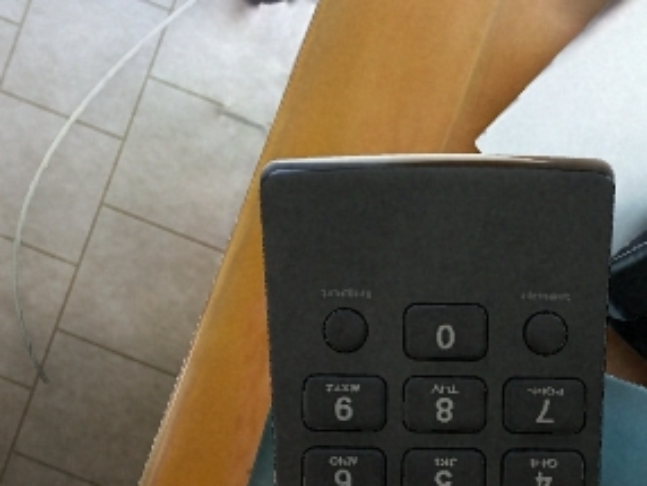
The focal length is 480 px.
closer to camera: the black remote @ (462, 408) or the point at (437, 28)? the black remote @ (462, 408)
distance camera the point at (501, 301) 0.059 metres
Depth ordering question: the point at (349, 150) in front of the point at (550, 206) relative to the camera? no
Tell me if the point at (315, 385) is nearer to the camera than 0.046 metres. no
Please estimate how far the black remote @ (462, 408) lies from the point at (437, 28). 0.243 metres
